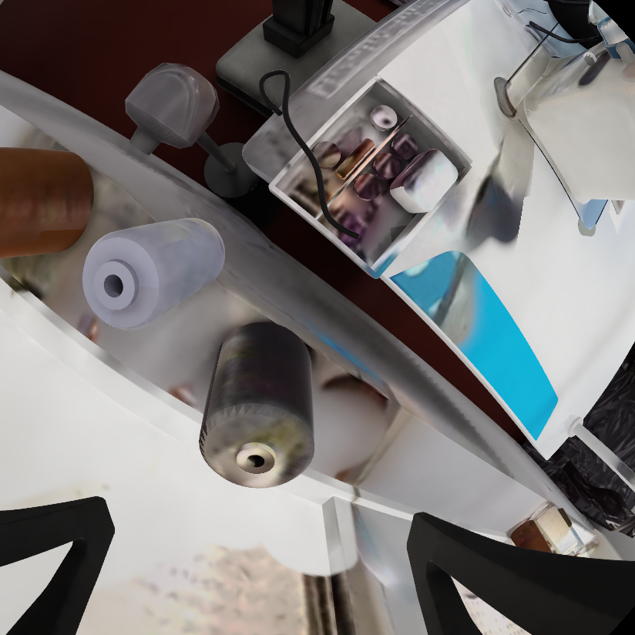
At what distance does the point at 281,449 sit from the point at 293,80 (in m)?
0.878

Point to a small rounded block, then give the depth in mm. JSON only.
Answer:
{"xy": [422, 196], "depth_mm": 197}

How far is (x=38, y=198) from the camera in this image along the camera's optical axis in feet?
0.381

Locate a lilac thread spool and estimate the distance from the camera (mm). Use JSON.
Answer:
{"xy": [146, 260], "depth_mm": 98}

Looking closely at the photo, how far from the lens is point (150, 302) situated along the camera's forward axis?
10.3 centimetres

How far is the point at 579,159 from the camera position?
18.1 cm

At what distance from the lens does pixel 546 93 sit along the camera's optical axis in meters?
0.166

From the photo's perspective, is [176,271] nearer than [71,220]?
Yes

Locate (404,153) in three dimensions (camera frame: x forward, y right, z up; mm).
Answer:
(208, 70, 128)

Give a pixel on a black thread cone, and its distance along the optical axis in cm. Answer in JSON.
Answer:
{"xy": [273, 433], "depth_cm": 13.5}

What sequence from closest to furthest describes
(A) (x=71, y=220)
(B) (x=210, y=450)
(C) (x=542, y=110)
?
(B) (x=210, y=450), (A) (x=71, y=220), (C) (x=542, y=110)

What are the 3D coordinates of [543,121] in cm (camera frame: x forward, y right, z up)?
(18.3, 21.1, 17.9)

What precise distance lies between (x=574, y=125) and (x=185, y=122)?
1.447ft

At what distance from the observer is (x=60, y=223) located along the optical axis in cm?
14.6

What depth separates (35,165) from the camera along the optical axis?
0.110 meters

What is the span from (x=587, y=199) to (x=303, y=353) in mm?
333

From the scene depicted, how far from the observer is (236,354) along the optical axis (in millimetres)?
179

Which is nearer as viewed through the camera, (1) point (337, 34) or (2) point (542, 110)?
(2) point (542, 110)

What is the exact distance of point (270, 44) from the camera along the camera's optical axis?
1.991 ft

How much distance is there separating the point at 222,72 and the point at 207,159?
0.294 m
